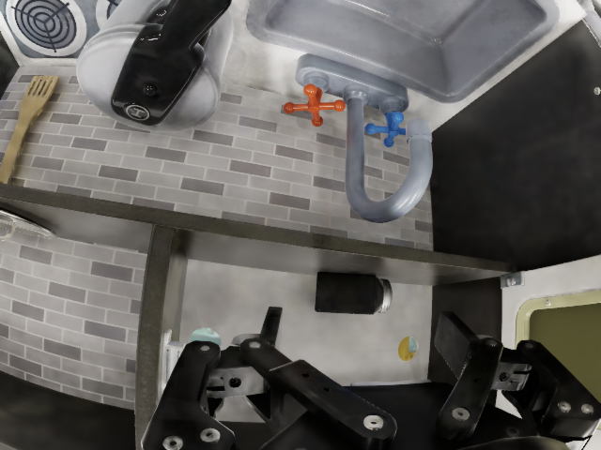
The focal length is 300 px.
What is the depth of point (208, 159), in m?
0.296
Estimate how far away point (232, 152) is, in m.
0.306
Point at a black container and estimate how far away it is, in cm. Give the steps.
Position in the image: (369, 297)
Opposite edges: (315, 291), (392, 295)
Apparent size = sqrt((392 - 315)^2 + (295 - 291)^2) = 77 px
Actual size: about 6.7 cm
Depth = focal length * actual size / apparent size = 300 * 6.7 / 77 = 26.1 cm
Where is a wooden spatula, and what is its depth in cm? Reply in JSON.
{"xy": [42, 85], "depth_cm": 23.9}
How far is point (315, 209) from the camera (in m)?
0.319
